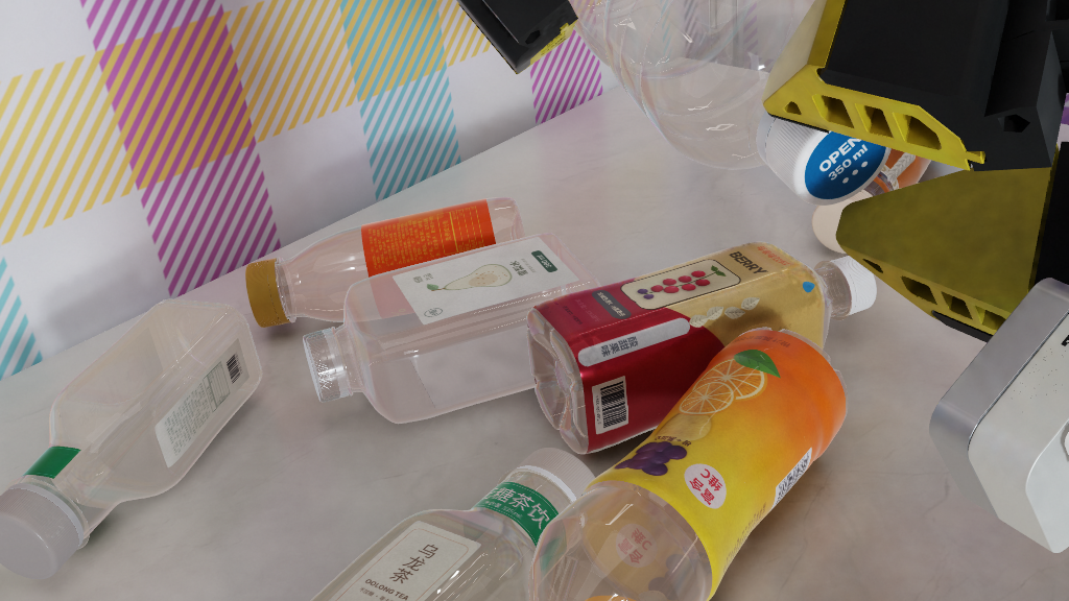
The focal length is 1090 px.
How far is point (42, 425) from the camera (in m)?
0.60
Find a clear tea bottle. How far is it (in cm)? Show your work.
Location: (174, 404)
Edge pixels: (83, 370), (195, 462)
Apparent size = √((195 - 83)² + (462 - 370)²) = 145 px
True size ≈ 7.0 cm
Distance from the camera = focal length · true size / apparent size = 1090 · 7.0 / 145 = 52.6 cm
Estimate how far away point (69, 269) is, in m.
0.66
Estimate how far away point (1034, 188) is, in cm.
30.2
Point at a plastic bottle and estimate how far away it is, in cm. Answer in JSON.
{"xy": [418, 339], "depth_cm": 54.0}
